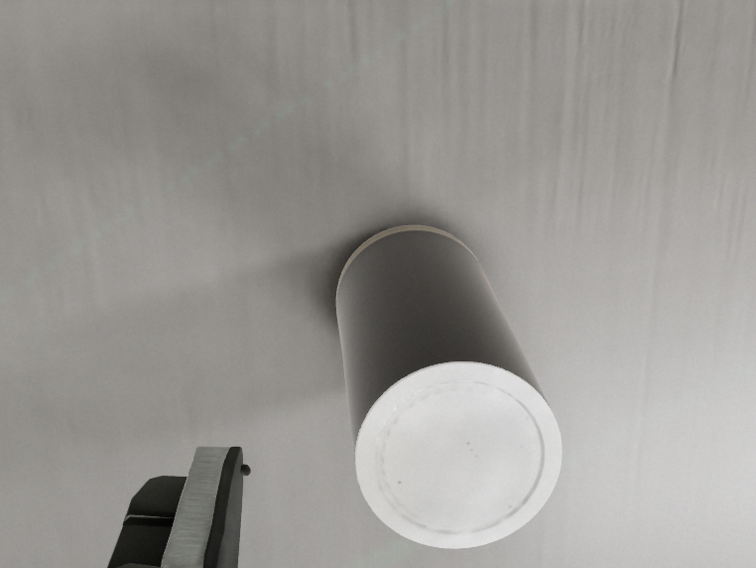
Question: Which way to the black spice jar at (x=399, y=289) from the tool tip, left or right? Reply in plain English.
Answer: To center on the black spice jar at (x=399, y=289), the arm must translate left.

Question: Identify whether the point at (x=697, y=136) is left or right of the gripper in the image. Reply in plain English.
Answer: From the hand's current position, the point at (x=697, y=136) is to the right.

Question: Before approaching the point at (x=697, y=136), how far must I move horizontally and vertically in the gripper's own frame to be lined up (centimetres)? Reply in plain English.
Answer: The in-plane displacement from the gripper axis to the point at (x=697, y=136) amounts to 6.4 centimetres to the right and 3.5 centimetres up.

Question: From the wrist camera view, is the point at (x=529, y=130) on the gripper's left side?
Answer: No.

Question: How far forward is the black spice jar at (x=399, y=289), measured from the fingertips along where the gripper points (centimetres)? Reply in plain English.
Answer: The black spice jar at (x=399, y=289) lies ahead of the gripper tips, along the gripper axis, by 7.7 centimetres.

